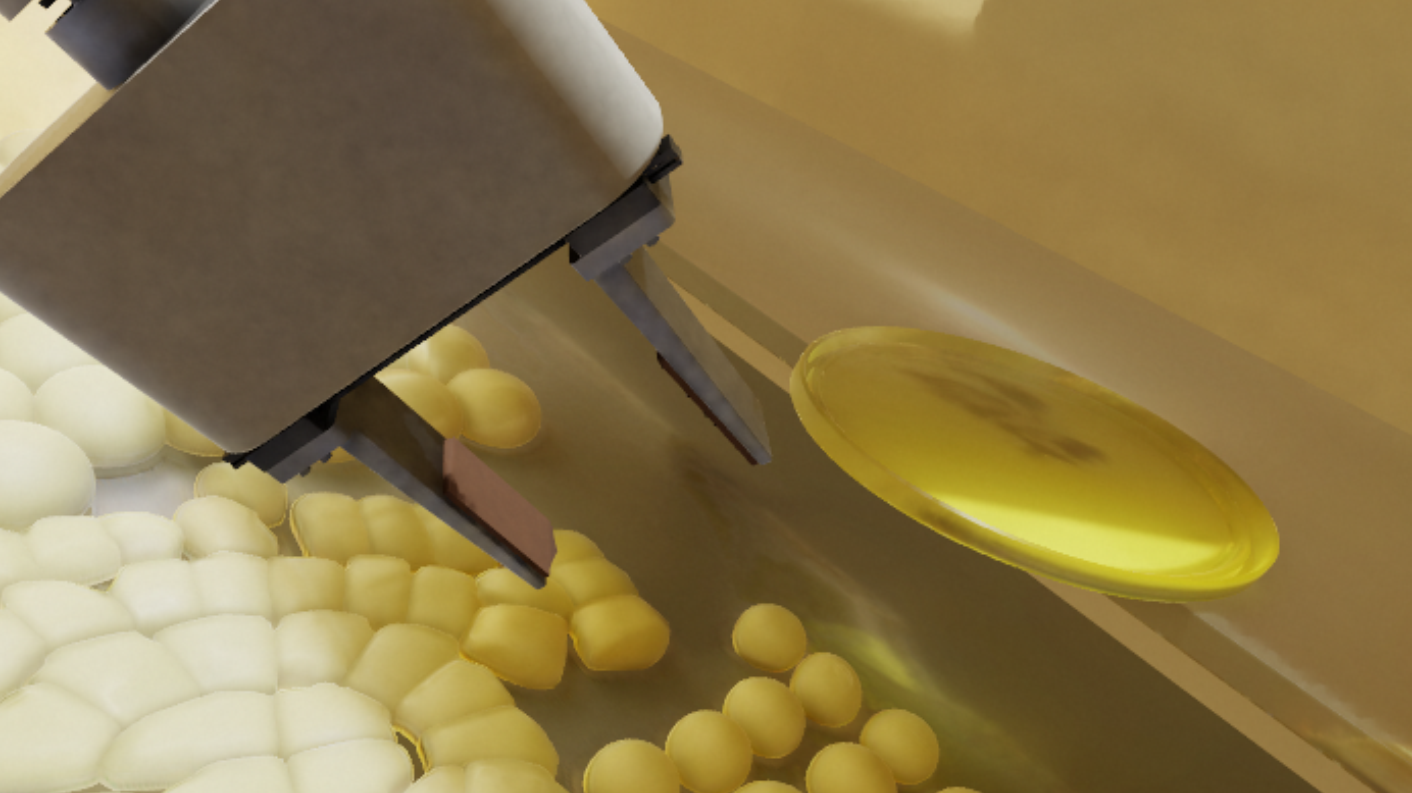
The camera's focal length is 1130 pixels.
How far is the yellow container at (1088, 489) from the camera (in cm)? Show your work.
Actual size ≈ 21.4 cm
Endpoints: (796, 364), (1268, 566)
Size in pixels = sqrt((1268 - 796)^2 + (566 - 364)^2) = 513 px
Distance = focal length * actual size / size in pixels = 1130 * 21.4 / 513 = 47.1 cm
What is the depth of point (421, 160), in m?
0.244
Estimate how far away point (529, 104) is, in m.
0.238
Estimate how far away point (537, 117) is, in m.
0.240
